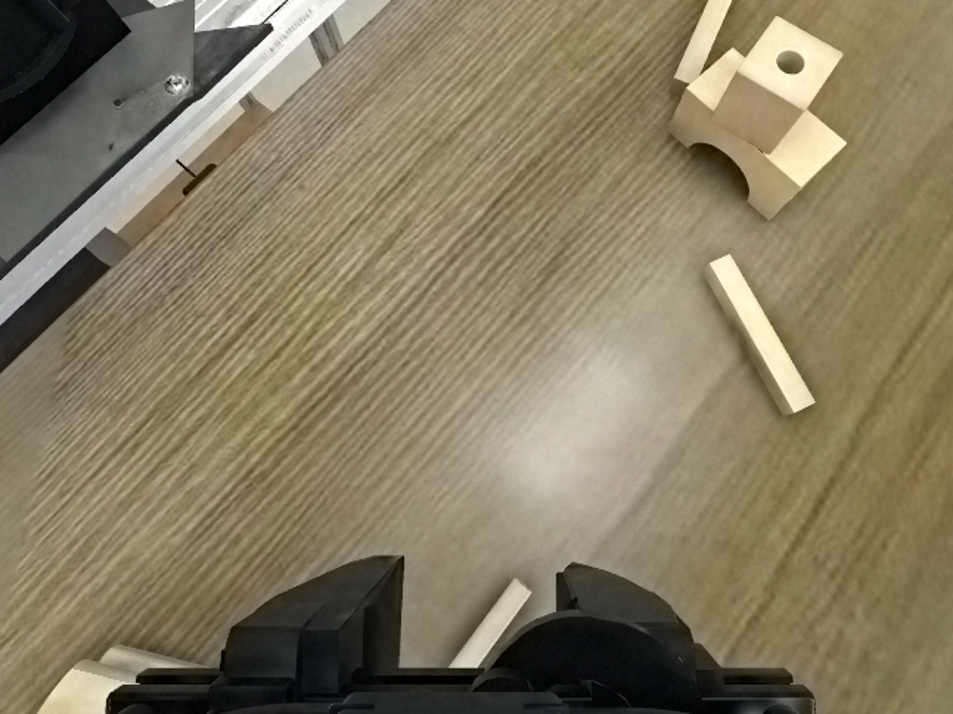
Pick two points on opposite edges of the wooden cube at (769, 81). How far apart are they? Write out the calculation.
Real size ≈ 2.8 cm
Endpoints: (742, 63), (808, 107)
Size in pixels = √((808 - 742)² + (107 - 63)²) = 79 px
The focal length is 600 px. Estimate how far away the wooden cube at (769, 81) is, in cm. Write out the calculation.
Distance = focal length × real size / size in pixels = 600 × 2.8 / 79 = 21.3 cm
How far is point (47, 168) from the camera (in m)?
0.268
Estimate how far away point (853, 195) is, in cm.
27.0
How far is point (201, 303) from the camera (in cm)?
25.3
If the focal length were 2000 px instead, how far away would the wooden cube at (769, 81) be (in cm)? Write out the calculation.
Distance = focal length × real size / size in pixels = 2000 × 2.8 / 79 = 70.9 cm
